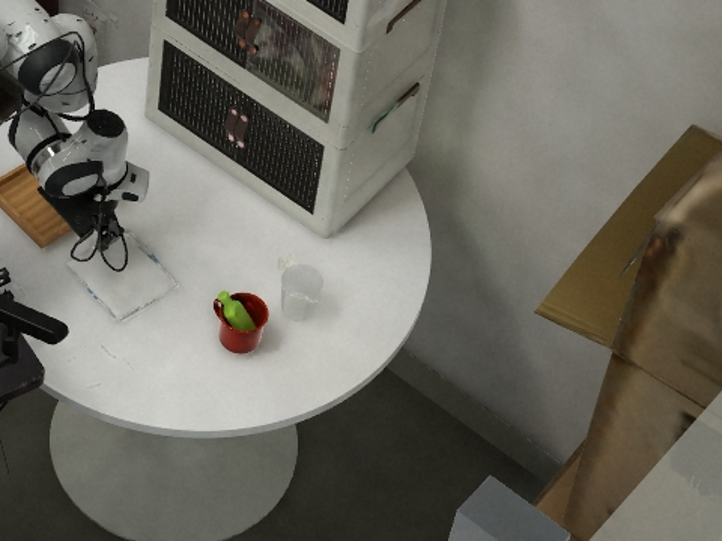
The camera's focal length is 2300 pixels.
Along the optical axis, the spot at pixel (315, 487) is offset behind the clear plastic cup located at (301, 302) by 0.72 m.
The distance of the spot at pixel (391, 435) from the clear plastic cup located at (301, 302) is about 0.90 m.
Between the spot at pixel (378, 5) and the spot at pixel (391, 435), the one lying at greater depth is the spot at pixel (391, 435).
